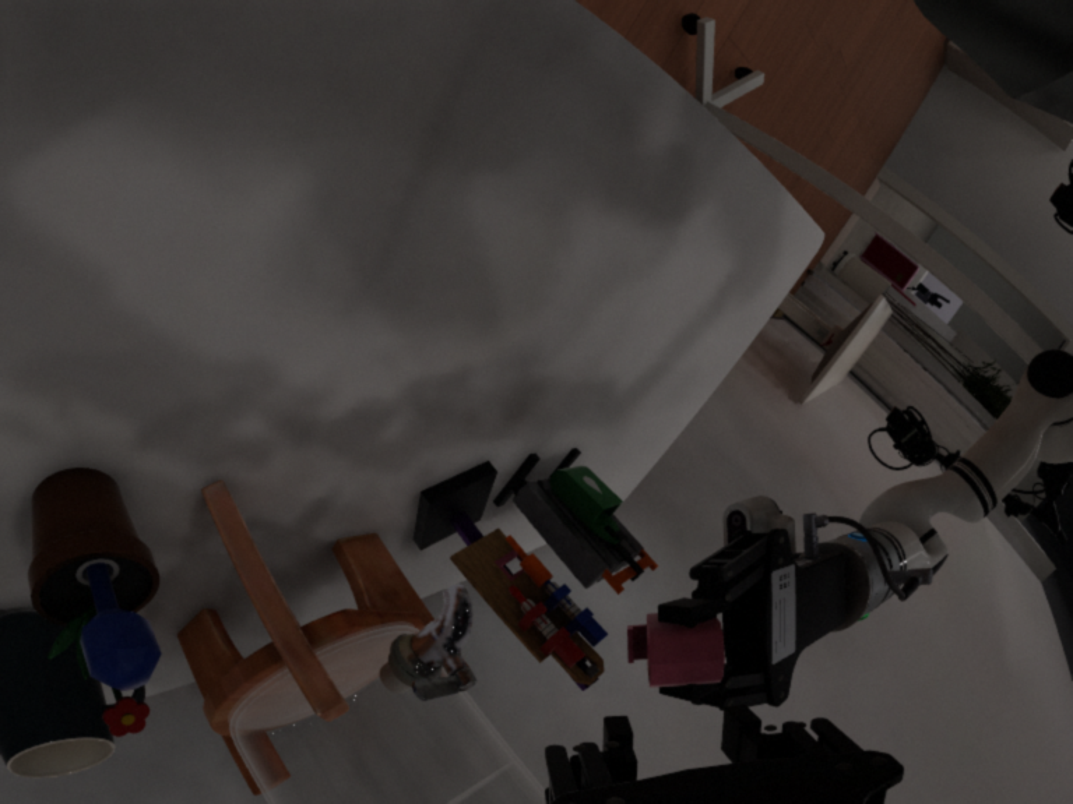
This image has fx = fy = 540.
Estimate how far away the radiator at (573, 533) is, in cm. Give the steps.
Real span ≈ 15.1 cm
Edges: (511, 476), (625, 581)
Span in pixels = √((625 - 511)² + (581 - 476)²) = 155 px
Depth = focal length · real span / span in pixels = 540 · 15.1 / 155 = 52.6 cm
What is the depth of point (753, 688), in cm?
21.5
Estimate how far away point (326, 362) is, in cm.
26.3
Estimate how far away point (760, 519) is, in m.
0.370
